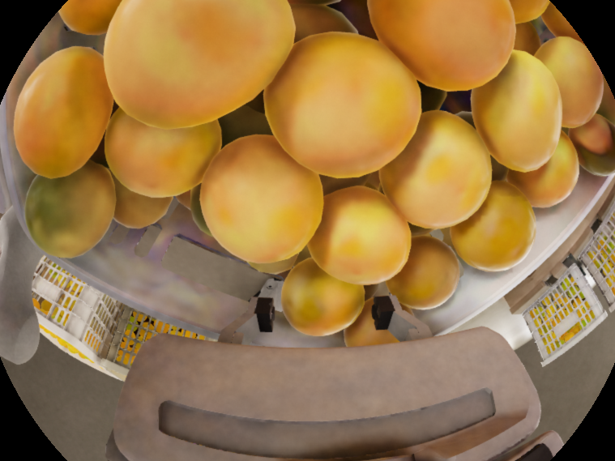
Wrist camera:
<question>How far is the point at (x=60, y=243) from me, looking through this camera in meters?</question>
<answer>Approx. 0.071 m</answer>
<question>What's the distance to the fruit at (x=369, y=96) from the camera position in meters?</question>
<answer>Approx. 0.060 m</answer>
<question>distance from camera to the point at (x=197, y=121) in meters?</question>
<answer>Approx. 0.063 m</answer>
<question>Please estimate how far the fruit at (x=369, y=96) lies from the point at (x=457, y=410). Use meters.</question>
<answer>Approx. 0.124 m</answer>
<question>How long would a straight line from the point at (x=60, y=243) to the point at (x=373, y=179) be in meters?</question>
<answer>Approx. 0.216 m</answer>
<question>distance camera the point at (x=496, y=285)
Use meters.</question>
<answer>Approx. 0.132 m</answer>
